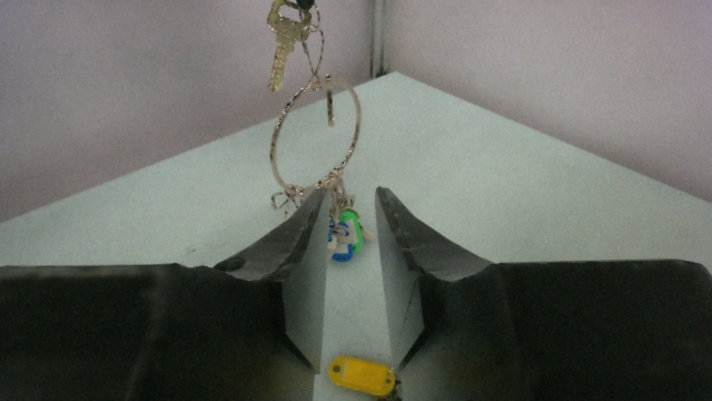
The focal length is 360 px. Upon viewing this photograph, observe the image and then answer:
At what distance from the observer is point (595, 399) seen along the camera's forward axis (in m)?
0.03

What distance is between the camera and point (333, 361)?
0.870 ft

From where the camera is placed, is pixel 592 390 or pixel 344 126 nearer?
pixel 592 390

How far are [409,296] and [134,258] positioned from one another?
1.153 ft

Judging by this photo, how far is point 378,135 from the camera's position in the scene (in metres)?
0.50

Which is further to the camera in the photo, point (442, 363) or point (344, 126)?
point (344, 126)

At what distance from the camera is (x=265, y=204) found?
39.8cm

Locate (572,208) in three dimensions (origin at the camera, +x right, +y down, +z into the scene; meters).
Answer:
(0.236, 0.009, 0.390)

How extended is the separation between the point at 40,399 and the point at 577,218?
17.18 inches

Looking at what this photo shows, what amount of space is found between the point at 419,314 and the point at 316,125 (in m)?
0.48

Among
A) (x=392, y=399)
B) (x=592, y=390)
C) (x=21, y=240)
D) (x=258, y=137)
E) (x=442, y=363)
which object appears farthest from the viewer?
(x=258, y=137)

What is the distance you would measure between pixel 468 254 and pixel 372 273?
25.6cm

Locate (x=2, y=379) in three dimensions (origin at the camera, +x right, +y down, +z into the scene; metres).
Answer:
(-0.028, 0.014, 0.028)

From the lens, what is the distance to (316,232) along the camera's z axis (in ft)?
0.35

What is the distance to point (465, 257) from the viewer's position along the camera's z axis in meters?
0.08

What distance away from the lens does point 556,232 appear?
0.36 meters

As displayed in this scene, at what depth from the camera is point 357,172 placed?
0.44 m

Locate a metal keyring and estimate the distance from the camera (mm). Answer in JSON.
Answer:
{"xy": [328, 181], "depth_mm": 272}
